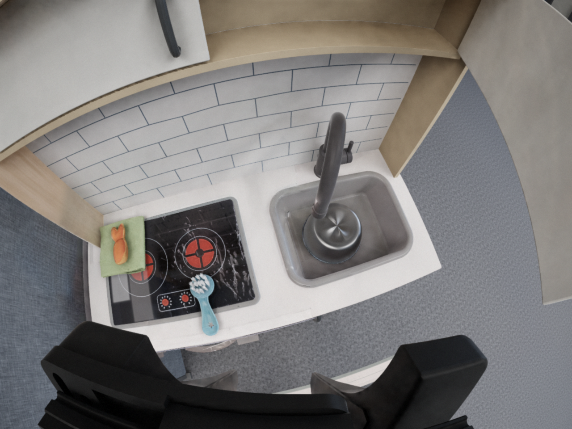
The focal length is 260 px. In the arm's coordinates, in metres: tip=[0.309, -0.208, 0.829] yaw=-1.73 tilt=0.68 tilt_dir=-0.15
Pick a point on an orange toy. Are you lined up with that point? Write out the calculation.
Orange toy: pixel (119, 247)
Going straight down, the gripper lands at: (278, 330)
Offset right in the image ~ -0.281 m
Offset up in the image ~ 0.130 m
Image right, in the arm's axes = (cos(yaw), sin(yaw)) = (cos(-1.73), sin(-1.73)) = (-0.159, -0.987)
Image up, in the arm's axes = (-sin(yaw), cos(yaw)) = (0.987, -0.159)
Move = offset right * image right + offset up * image up = -0.281 * (-0.159, -0.987) + 0.130 * (0.987, -0.159) = (0.173, 0.257) m
Goal = tip + move = (0.309, -0.208) + (0.173, 0.257) = (0.482, 0.049) m
Distance to move = sqrt(0.173**2 + 0.257**2) = 0.310 m
Lined up (within 0.02 m)? 0.310 >= 0.02, so no
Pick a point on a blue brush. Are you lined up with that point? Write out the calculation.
Blue brush: pixel (202, 288)
Going straight down, the gripper lands at: (278, 330)
Offset right in the image ~ -0.119 m
Offset up in the image ~ 0.077 m
Image right, in the arm's axes = (cos(yaw), sin(yaw)) = (cos(-1.73), sin(-1.73)) = (-0.159, -0.987)
Image up, in the arm's axes = (-sin(yaw), cos(yaw)) = (0.987, -0.159)
Move = offset right * image right + offset up * image up = -0.119 * (-0.159, -0.987) + 0.077 * (0.987, -0.159) = (0.095, 0.105) m
Goal = tip + move = (0.309, -0.208) + (0.095, 0.105) = (0.404, -0.103) m
Distance to move = sqrt(0.095**2 + 0.105**2) = 0.142 m
Lined up (within 0.02 m)? 0.142 >= 0.02, so no
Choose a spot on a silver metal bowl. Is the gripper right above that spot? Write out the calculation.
Silver metal bowl: pixel (342, 237)
Going straight down, the gripper lands at: (278, 330)
Offset right in the image ~ 0.108 m
Offset up in the image ~ 0.182 m
Image right, in the arm's axes = (cos(yaw), sin(yaw)) = (cos(-1.73), sin(-1.73)) = (-0.159, -0.987)
Image up, in the arm's axes = (-sin(yaw), cos(yaw)) = (0.987, -0.159)
Move = offset right * image right + offset up * image up = 0.108 * (-0.159, -0.987) + 0.182 * (0.987, -0.159) = (0.162, -0.136) m
Goal = tip + move = (0.309, -0.208) + (0.162, -0.136) = (0.471, -0.344) m
Distance to move = sqrt(0.162**2 + (-0.136)**2) = 0.212 m
Lined up (within 0.02 m)? 0.212 >= 0.02, so no
